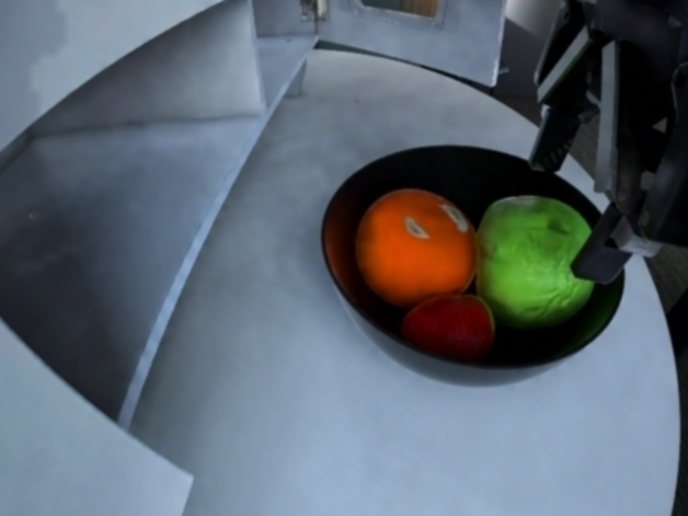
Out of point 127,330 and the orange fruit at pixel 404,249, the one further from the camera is the orange fruit at pixel 404,249.
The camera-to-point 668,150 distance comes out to 8.5 centimetres.
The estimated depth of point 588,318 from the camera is 18.6 centimetres.
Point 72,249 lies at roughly 19.0 centimetres from the camera.
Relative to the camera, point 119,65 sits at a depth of 25.5 centimetres.
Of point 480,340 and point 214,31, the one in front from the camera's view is point 480,340.
